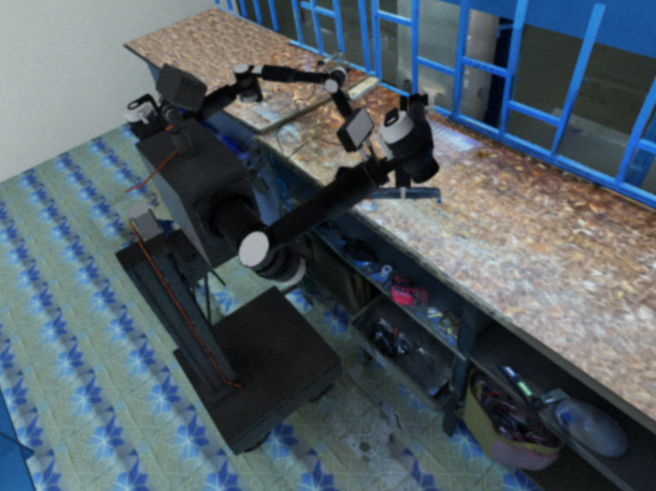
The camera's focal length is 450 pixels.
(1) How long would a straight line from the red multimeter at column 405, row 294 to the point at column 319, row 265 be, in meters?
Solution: about 0.59 metres
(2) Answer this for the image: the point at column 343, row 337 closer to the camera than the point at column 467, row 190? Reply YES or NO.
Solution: NO
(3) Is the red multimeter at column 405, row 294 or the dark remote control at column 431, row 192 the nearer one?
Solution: the dark remote control
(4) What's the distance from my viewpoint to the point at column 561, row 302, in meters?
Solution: about 1.14 metres
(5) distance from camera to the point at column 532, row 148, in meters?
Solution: about 1.53 metres
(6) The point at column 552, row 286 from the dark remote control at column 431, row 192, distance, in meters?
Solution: about 0.42 metres
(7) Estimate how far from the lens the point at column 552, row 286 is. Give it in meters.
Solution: about 1.18 metres
